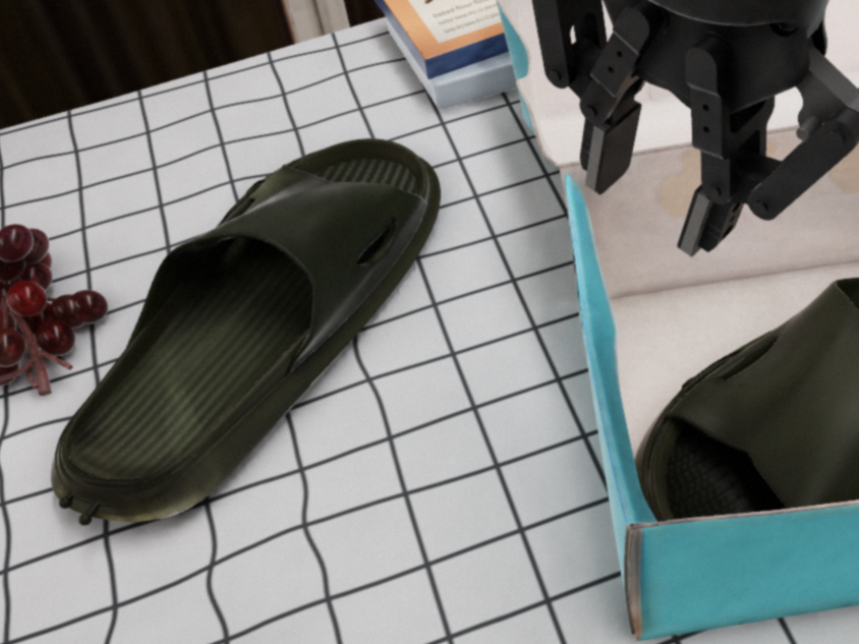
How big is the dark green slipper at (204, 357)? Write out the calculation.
True size ≈ 28.1 cm
Edges: (70, 508), (398, 143)
Apparent size = √((398 − 70)² + (508 − 143)²) = 491 px
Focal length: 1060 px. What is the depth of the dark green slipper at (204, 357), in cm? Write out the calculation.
Distance = focal length × true size ÷ apparent size = 1060 × 28.1 ÷ 491 = 60.7 cm
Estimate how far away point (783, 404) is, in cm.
49.3
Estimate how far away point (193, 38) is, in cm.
86.9
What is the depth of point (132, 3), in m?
0.833
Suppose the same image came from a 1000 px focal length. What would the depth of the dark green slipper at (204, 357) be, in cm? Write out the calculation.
Distance = focal length × true size ÷ apparent size = 1000 × 28.1 ÷ 491 = 57.2 cm
